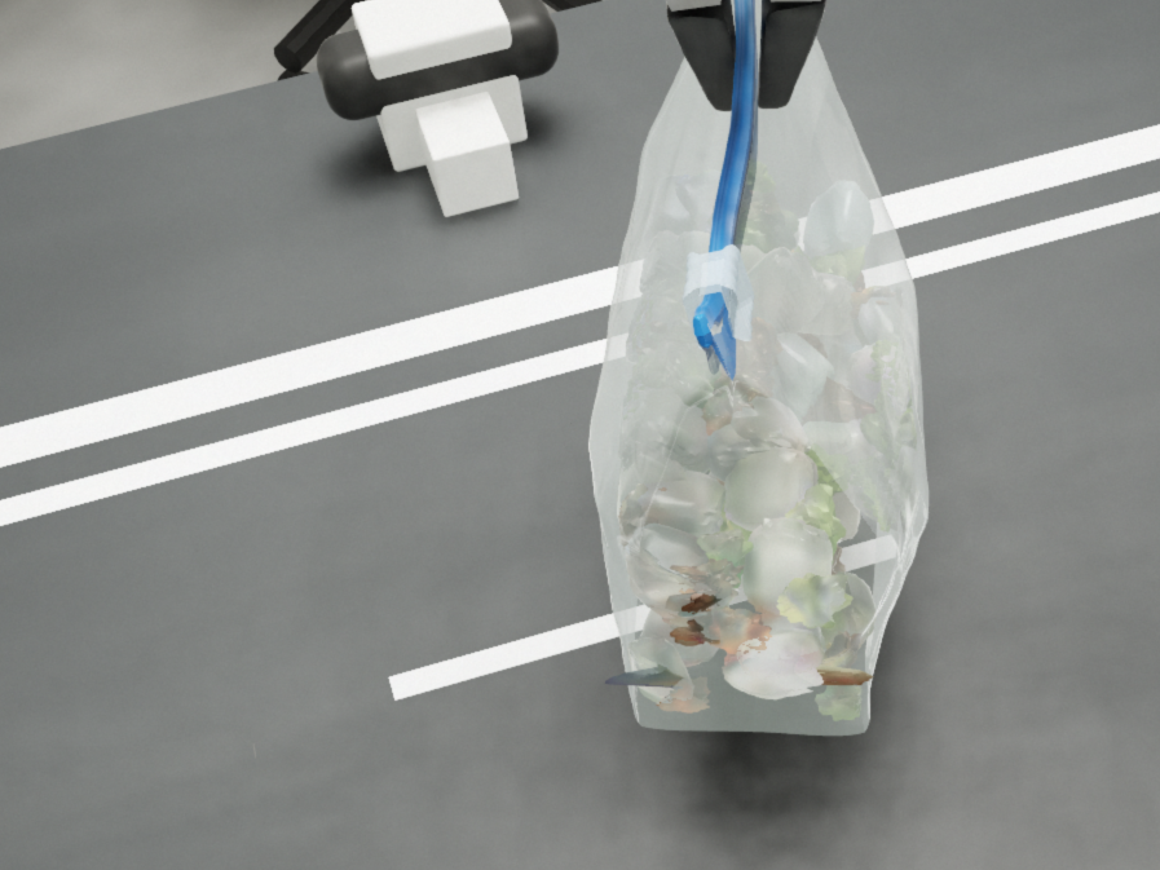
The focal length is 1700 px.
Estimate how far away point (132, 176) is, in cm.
65.7
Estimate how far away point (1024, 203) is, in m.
0.585
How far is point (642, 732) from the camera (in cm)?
45.2
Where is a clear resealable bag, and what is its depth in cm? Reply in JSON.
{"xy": [811, 428], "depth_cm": 33.3}
